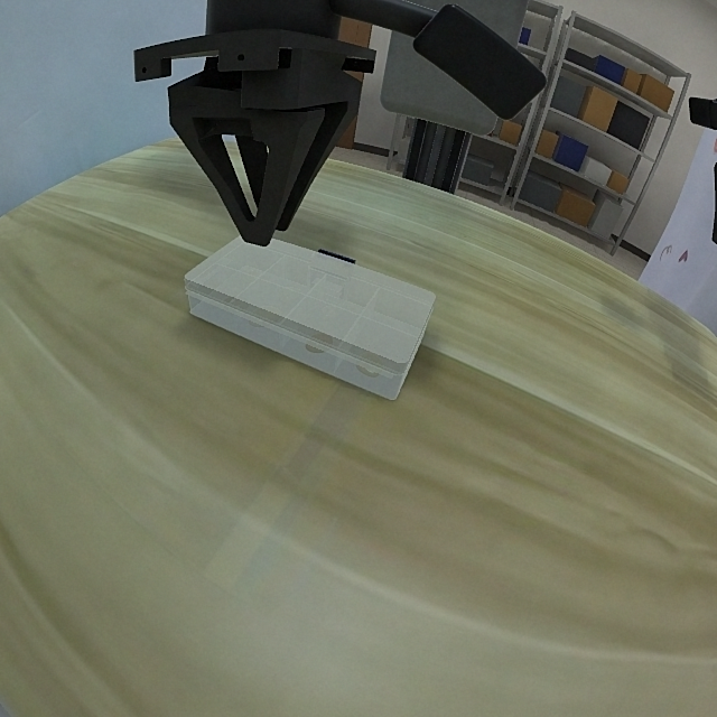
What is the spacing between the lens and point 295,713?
0.264 ft

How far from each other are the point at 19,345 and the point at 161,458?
0.154 metres

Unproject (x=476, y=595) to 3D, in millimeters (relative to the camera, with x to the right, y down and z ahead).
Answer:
(49, 99, 120)

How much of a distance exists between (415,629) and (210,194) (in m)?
0.405

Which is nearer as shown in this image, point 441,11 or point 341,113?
point 441,11

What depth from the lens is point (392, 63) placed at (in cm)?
36.3

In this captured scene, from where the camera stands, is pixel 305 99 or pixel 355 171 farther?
pixel 355 171

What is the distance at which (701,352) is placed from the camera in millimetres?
287

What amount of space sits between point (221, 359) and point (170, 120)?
12.6 cm

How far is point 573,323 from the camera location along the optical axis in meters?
0.264

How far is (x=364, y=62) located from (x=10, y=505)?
0.930 feet

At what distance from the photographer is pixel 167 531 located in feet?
0.395

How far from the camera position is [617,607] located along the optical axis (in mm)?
112

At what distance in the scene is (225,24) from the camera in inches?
3.21

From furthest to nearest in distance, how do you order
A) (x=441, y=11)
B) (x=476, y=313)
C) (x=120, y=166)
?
(x=120, y=166) → (x=476, y=313) → (x=441, y=11)

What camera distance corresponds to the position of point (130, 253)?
0.246m

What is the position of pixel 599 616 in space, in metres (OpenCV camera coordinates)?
(0.115, 0.123, 0.110)
